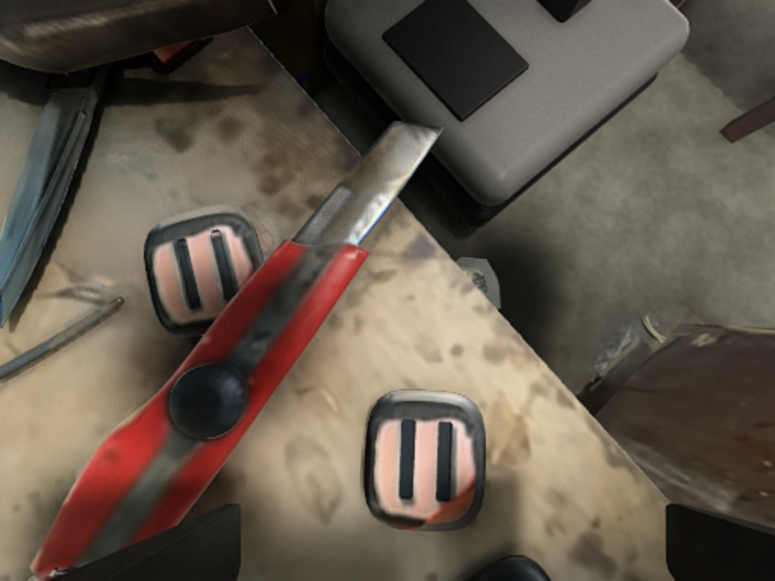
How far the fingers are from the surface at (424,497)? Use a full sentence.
The gap from the gripper tips to the surface at (424,497) is around 1.6 inches.
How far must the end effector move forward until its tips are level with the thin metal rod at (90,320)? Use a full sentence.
Only counting the approach direction, the thin metal rod at (90,320) is forward of the fingertip plane by 1.6 inches.
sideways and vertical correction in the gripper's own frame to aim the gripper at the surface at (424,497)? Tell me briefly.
Shift 0.1 inches left and 0.6 inches down.
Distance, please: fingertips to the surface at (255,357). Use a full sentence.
The distance from the fingertips to the surface at (255,357) is 2.8 inches.
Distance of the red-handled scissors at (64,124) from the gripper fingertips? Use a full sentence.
The gap between the jaw tips and the red-handled scissors at (64,124) is about 7.0 inches.
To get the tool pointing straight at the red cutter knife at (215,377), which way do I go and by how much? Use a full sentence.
Lining up the fingers on the red cutter knife at (215,377) means moving them 2.5 inches left and 1.0 inches up.
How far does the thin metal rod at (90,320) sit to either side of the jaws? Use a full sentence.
The left-right offset of the thin metal rod at (90,320) with respect to the end effector is 4.7 inches left.
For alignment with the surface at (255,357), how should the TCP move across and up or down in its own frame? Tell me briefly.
Go 2.2 inches left and 1.2 inches up.
